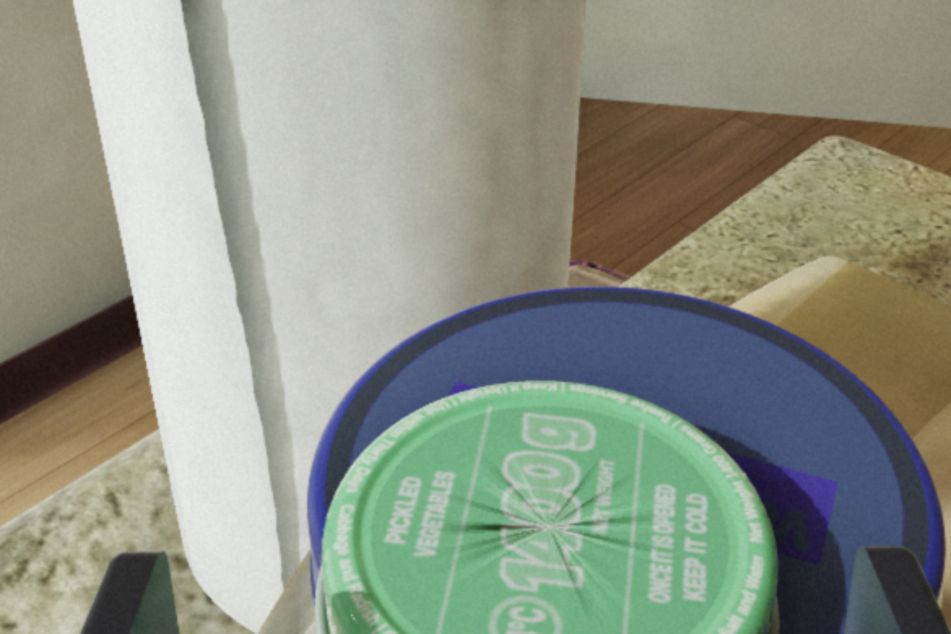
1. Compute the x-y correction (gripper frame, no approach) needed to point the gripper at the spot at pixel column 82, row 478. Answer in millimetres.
Move 158 mm left and 163 mm down.
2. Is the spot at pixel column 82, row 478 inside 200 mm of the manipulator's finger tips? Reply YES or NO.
NO
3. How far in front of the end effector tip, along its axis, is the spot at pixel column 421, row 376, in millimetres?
The spot at pixel column 421, row 376: 71 mm.
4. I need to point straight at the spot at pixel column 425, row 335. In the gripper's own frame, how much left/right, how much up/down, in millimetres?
Shift 16 mm left and 14 mm down.
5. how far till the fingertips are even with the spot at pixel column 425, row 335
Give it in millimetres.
About 84 mm along the axis.
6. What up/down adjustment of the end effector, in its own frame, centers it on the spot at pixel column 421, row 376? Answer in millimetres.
It's 16 mm down in the gripper's frame.
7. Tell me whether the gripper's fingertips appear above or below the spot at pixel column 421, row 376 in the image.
In the image, the gripper's fingertips are below the spot at pixel column 421, row 376.
